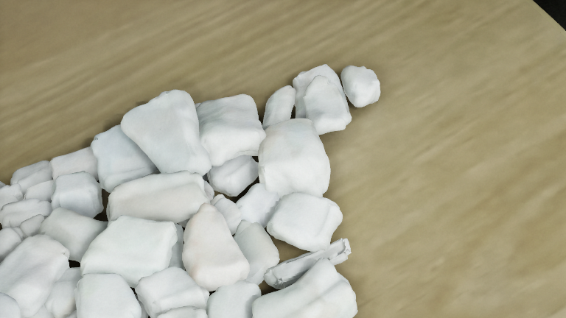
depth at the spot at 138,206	32.6 cm.
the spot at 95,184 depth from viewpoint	34.4 cm.
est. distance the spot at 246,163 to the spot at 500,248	8.2 cm.
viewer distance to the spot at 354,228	33.0 cm.
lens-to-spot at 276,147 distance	33.4 cm.
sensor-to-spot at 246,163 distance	34.3 cm.
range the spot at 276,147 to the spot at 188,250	4.3 cm.
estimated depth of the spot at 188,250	31.7 cm.
